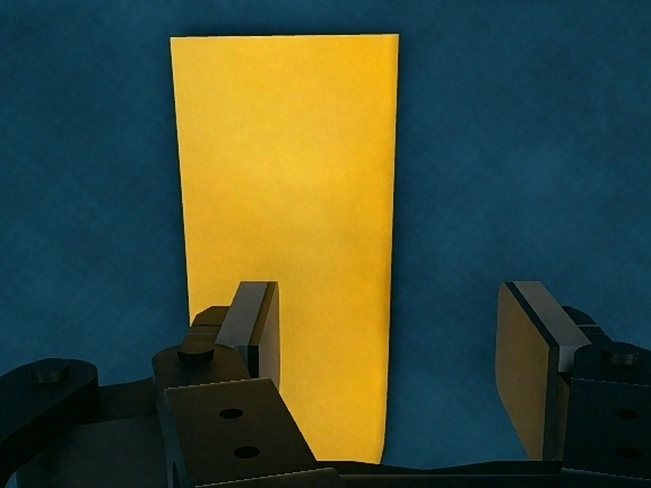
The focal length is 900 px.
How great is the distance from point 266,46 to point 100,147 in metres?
0.040

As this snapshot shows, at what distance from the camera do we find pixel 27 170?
7.23 inches

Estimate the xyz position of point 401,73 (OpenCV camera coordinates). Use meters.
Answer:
(0.015, -0.034, 0.179)

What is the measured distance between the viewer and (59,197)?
0.186 m

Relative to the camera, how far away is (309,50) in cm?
17.4

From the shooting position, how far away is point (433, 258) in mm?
193

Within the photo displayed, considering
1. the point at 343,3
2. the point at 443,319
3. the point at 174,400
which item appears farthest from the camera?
the point at 443,319

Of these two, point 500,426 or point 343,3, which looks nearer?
point 343,3

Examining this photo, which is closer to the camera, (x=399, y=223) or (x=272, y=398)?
(x=272, y=398)

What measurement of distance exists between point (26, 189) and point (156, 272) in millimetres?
32

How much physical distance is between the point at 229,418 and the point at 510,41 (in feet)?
0.363

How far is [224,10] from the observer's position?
173 mm

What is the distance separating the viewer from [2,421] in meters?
0.104

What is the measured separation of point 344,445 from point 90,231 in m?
0.075

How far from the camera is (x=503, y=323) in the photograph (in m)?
0.163

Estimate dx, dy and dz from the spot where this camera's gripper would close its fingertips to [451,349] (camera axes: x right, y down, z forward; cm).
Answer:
(1.7, 0.6, 3.8)

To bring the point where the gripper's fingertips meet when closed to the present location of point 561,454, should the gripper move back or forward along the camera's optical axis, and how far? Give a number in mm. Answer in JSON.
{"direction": "back", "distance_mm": 34}

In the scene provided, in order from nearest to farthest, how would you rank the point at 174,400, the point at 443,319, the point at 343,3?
the point at 174,400
the point at 343,3
the point at 443,319

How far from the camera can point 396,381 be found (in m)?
0.204

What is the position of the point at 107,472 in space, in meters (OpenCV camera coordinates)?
(-0.028, 0.030, 0.117)

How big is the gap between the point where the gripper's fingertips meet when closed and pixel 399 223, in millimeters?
35

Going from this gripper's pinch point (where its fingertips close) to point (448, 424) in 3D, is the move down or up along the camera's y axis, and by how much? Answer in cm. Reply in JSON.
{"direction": "down", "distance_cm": 2.4}

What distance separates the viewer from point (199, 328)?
0.493ft

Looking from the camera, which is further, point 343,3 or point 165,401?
point 343,3

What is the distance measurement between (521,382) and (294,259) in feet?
0.198

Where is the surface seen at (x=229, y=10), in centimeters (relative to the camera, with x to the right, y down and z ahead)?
(-1.8, -4.5, 17.3)
